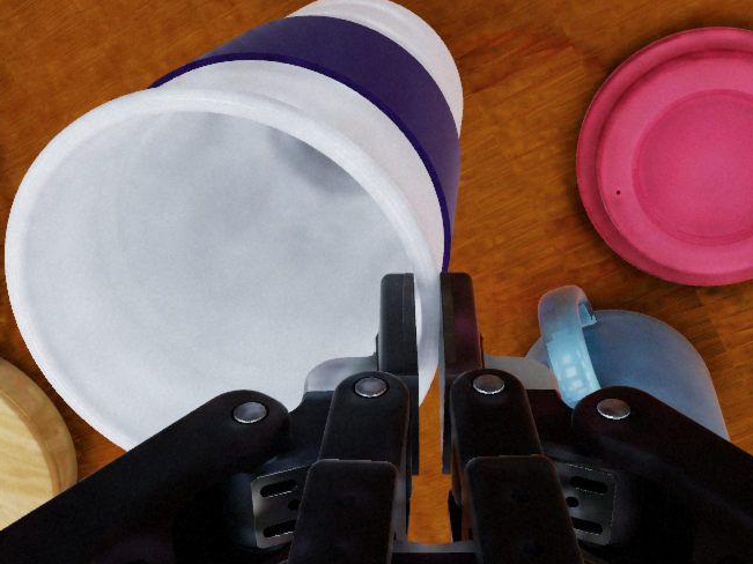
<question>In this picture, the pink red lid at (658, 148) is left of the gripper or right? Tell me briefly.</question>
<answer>Confirmed: right.</answer>
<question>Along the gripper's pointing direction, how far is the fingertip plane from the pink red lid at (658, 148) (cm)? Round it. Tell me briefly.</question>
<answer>15 cm more.</answer>
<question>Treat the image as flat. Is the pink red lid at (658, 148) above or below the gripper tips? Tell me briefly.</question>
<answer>The pink red lid at (658, 148) appears above the gripper tips in the image.</answer>
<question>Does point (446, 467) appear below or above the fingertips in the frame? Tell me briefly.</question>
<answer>In the frame, point (446, 467) is below the fingertips.</answer>
